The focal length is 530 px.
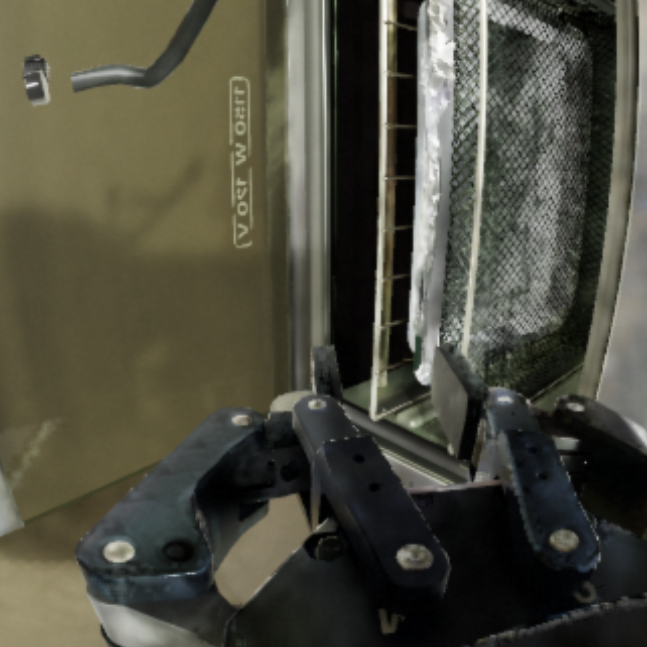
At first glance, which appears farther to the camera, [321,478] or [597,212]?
[597,212]

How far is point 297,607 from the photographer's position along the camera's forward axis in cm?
7.1

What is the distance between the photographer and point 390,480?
9.0 cm

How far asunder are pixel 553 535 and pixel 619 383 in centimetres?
18.1

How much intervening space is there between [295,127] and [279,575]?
11.87 inches

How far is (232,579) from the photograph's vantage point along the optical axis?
45.5cm

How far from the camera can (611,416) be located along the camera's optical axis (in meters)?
0.12

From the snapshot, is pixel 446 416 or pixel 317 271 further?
pixel 317 271

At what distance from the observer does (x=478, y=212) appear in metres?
0.26

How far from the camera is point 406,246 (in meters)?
0.40

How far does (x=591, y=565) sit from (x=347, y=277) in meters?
0.31

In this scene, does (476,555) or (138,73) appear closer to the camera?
(476,555)

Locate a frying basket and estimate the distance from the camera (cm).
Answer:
[480,170], 25.3 cm

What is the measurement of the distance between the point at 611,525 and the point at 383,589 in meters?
0.05

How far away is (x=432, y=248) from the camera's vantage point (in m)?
0.30

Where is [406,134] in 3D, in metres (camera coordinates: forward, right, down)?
(0.371, 0.061, -0.140)

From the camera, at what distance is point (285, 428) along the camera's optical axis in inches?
4.96

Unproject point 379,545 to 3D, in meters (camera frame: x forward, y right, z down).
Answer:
(0.075, 0.009, 0.033)
